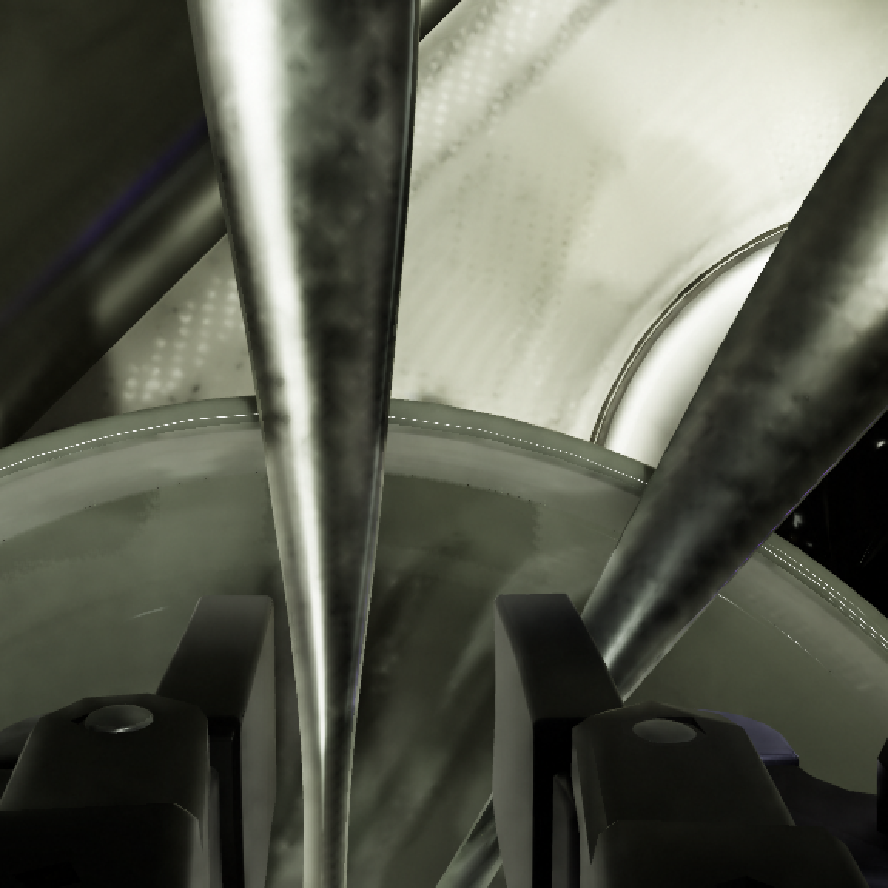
offset to pixel (x=130, y=0), gripper frame (cm; count right and down and forward as positive) ... (-3.0, -7.2, 3.9)
move to pixel (x=450, y=447) in tool frame (cm; positive means right and down and forward) ... (0.7, -2.4, 0.6)
